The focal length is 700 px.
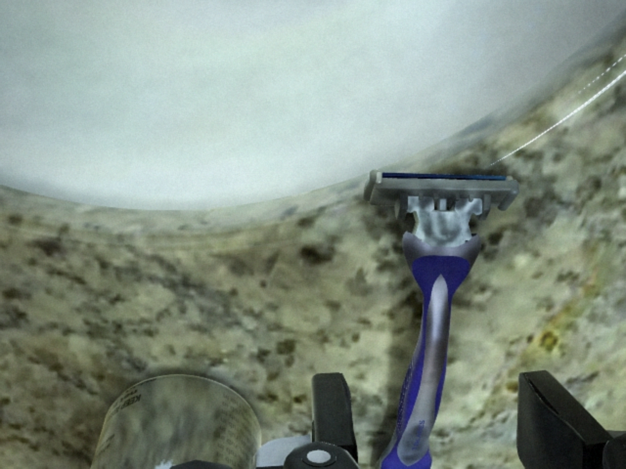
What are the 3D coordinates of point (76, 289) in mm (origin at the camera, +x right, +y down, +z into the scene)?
(-70, 16, 209)

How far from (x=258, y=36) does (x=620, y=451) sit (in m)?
0.202

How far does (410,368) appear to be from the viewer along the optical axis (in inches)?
8.05

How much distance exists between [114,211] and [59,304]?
0.107 ft

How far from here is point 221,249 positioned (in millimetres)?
203

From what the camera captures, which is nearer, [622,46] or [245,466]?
[622,46]

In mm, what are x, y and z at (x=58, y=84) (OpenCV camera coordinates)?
(-90, -53, 249)

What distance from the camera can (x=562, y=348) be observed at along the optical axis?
0.738ft

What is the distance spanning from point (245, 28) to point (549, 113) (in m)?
0.131

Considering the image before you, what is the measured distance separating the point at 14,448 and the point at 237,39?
6.62 inches

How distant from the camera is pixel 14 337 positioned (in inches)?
8.57

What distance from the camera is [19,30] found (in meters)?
0.247

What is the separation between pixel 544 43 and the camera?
0.741 ft

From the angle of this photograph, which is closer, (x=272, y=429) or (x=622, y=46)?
(x=622, y=46)

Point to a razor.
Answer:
(443, 246)

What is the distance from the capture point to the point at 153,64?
0.261m

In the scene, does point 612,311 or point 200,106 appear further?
point 200,106

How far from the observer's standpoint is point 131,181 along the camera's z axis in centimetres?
23.6
